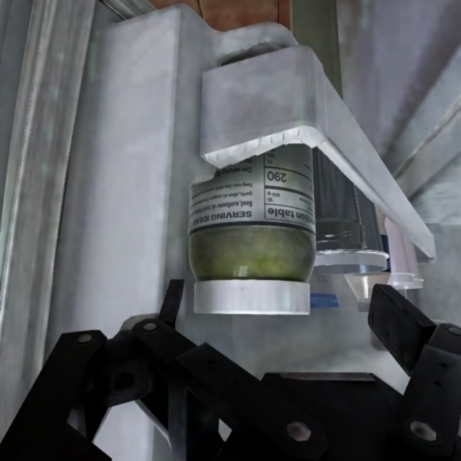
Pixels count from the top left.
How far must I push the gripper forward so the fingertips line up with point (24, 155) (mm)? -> 13 mm.
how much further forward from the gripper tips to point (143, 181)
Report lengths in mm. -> 21 mm.
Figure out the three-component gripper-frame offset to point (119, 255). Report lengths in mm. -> Left by 76 mm, up by 15 mm, forward by 7 mm.
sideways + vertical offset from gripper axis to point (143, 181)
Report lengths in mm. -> Left by 65 mm, up by 50 mm.
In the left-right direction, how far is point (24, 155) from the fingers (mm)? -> Left by 118 mm.
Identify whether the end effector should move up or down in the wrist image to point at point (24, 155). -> Up.
